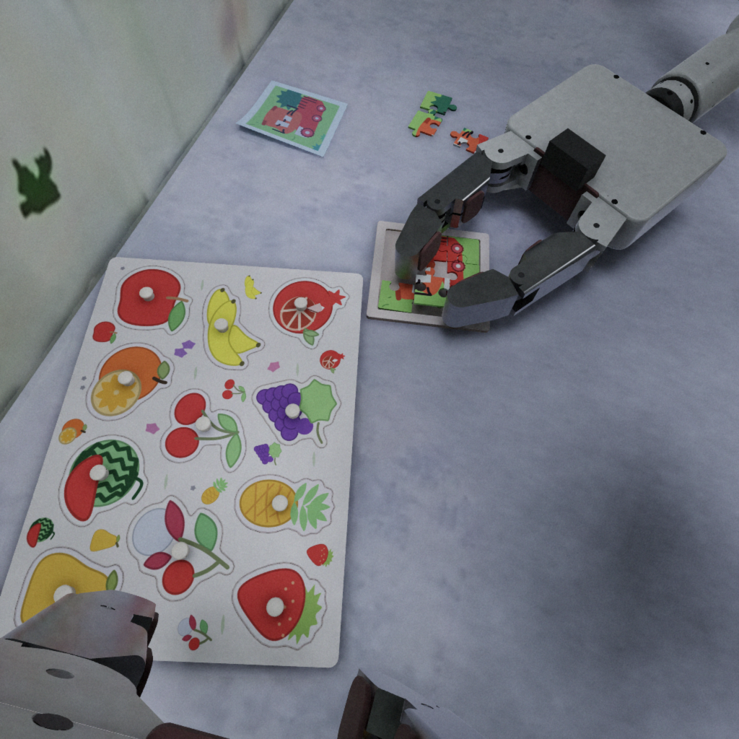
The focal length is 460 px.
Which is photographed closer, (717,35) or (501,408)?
(501,408)

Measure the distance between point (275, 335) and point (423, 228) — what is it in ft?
0.49

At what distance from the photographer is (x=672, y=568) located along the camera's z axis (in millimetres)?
333

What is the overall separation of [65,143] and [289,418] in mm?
277

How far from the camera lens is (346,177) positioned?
47.3 cm

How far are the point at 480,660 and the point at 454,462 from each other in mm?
130

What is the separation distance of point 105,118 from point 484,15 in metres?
0.49

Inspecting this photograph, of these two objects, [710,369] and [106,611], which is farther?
[710,369]

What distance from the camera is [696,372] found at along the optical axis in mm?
401

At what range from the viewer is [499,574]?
325 millimetres

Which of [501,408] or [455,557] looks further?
[501,408]

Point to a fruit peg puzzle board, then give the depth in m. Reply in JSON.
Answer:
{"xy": [210, 637], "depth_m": 0.293}

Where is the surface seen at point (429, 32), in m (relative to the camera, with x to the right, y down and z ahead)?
(0.075, -0.423, 0.583)

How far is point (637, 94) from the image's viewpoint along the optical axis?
0.43 meters

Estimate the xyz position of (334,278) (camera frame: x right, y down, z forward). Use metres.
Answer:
(-0.031, -0.080, 0.411)

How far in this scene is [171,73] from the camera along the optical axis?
0.45m

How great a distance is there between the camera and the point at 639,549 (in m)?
0.34

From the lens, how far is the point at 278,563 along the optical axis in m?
0.32
